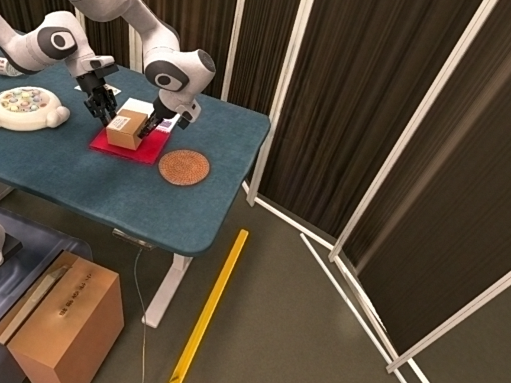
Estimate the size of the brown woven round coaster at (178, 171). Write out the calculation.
Physical span ≈ 15.8 cm
Edges: (158, 167), (209, 167)
Apparent span = 209 − 158 = 51 px
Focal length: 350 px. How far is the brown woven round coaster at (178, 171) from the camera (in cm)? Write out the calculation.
Distance = focal length × physical span ÷ apparent span = 350 × 15.8 ÷ 51 = 108.4 cm
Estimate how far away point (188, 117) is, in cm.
99.5
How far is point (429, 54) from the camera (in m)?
1.128
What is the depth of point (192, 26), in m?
1.734
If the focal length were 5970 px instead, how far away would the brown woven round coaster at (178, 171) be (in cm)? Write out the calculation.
Distance = focal length × physical span ÷ apparent span = 5970 × 15.8 ÷ 51 = 1849.5 cm
